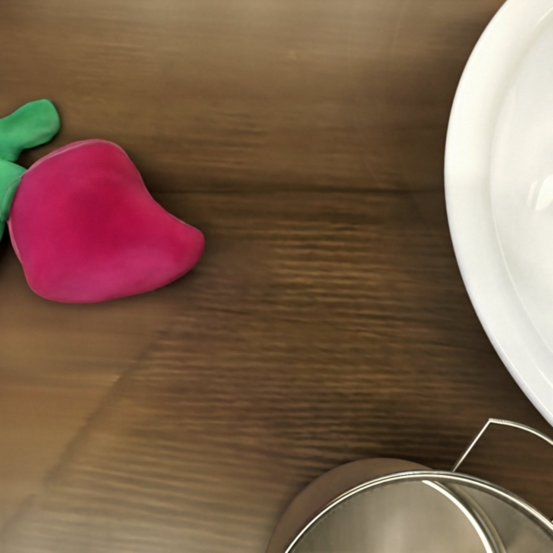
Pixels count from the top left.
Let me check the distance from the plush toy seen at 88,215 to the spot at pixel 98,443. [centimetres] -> The distance from the plush toy seen at 88,215 to the spot at pixel 98,443 is 8.8 centimetres.
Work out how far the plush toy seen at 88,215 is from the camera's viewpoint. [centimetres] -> The plush toy seen at 88,215 has a depth from the camera of 19.7 centimetres.
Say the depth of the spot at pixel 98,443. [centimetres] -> In camera coordinates, the spot at pixel 98,443 has a depth of 21.9 centimetres.
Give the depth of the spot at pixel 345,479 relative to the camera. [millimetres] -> The estimated depth of the spot at pixel 345,479 from the camera is 181 millimetres.
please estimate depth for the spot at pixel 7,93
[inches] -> Looking through the camera, the spot at pixel 7,93 is about 10.0 inches away.
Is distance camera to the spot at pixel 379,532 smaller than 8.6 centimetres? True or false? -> false
